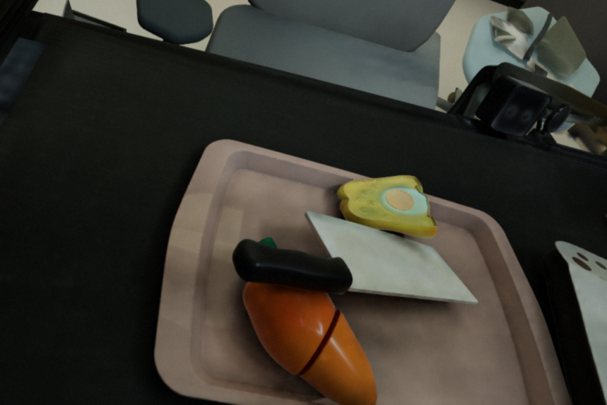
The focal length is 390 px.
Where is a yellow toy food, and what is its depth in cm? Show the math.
Position in the image: (372, 208)
Edges: (337, 191), (429, 209)
Span in pixels = sqrt((429 - 337)^2 + (209 - 191)^2) = 94 px
Physical span: about 5.8 cm
Depth = focal length * physical span / span in pixels = 390 * 5.8 / 94 = 24.1 cm
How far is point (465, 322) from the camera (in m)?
0.230
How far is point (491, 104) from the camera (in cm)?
36.8
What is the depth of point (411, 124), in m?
0.349
